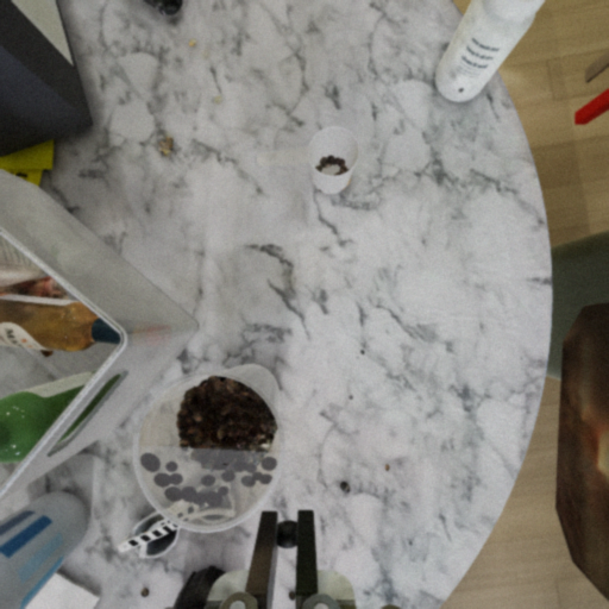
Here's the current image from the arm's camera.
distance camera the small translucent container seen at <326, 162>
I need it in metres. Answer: 0.300 m.
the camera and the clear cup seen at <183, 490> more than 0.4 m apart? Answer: no
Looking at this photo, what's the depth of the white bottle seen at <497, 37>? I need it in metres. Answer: 0.230 m from the camera.
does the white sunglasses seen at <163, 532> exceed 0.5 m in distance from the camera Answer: no
